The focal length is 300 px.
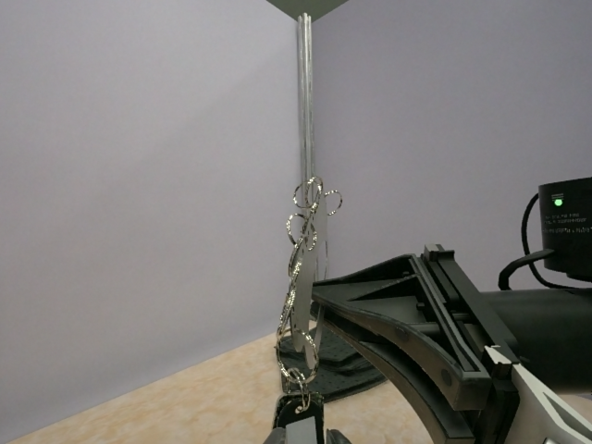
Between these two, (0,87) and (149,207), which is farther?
(149,207)

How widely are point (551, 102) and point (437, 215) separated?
0.295 meters

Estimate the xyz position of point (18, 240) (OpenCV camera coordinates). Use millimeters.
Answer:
(-433, 28, 462)

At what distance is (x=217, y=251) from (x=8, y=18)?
53.0 cm

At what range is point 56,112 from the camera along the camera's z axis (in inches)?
19.62

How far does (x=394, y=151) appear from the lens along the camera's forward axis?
76.9 centimetres

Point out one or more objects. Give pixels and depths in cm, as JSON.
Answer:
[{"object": "grey metal plate", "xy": [310, 237], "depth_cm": 18.0}]

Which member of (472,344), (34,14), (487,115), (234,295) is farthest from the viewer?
(234,295)

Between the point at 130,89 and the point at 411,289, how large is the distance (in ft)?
2.085

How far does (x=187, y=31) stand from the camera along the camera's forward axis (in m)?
0.670

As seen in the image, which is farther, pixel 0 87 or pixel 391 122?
pixel 391 122

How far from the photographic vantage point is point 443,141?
27.09 inches

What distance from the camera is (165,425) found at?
1.455 feet

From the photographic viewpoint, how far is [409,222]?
74.5 centimetres

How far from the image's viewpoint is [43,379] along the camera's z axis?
48.3cm

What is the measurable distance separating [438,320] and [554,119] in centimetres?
62.1

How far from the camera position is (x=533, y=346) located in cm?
15.0

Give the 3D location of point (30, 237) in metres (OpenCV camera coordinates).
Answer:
(-0.423, 0.024, 0.473)
